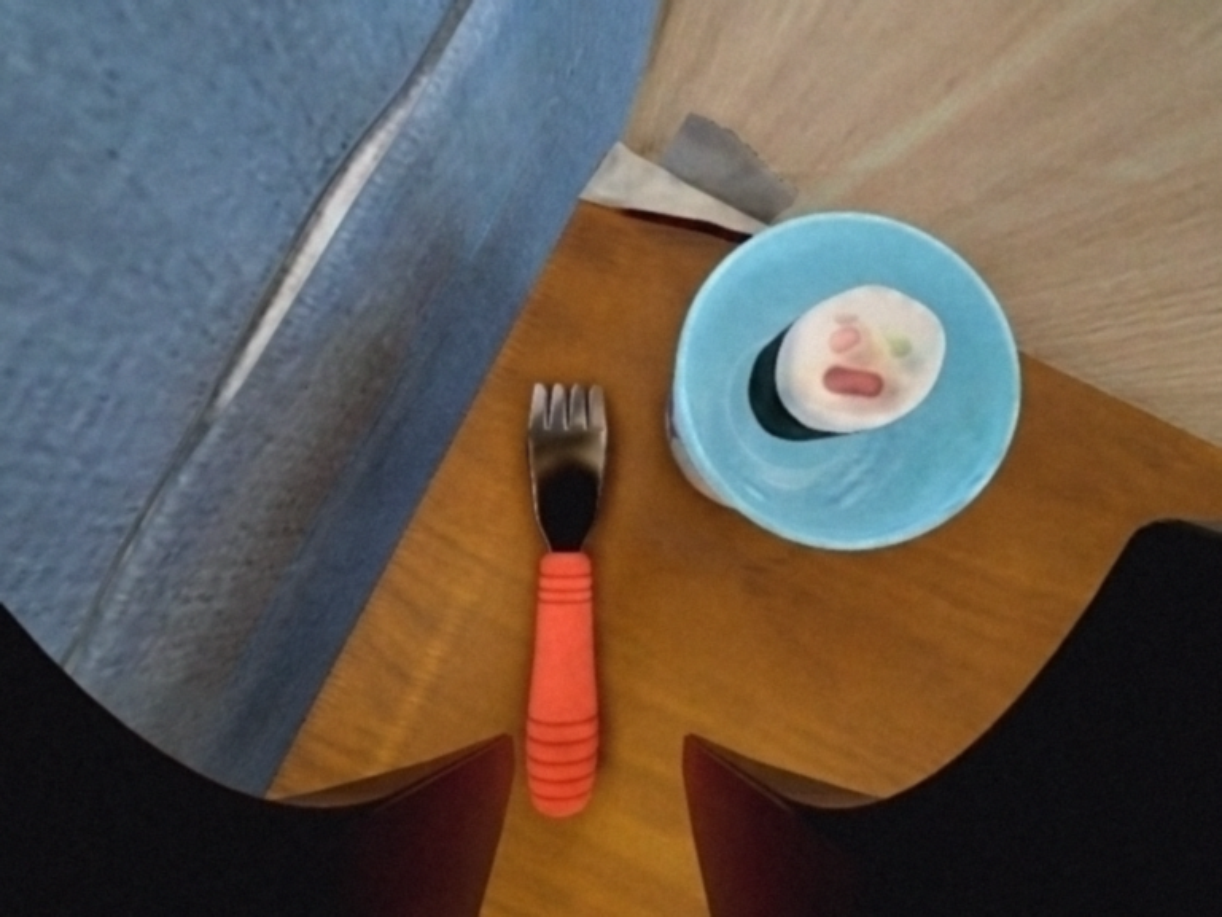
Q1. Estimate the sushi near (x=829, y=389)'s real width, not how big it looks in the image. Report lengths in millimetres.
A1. Approximately 28 mm

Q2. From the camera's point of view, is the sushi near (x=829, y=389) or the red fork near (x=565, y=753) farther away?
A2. The red fork

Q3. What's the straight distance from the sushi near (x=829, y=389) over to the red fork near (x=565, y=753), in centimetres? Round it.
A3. Approximately 13 cm

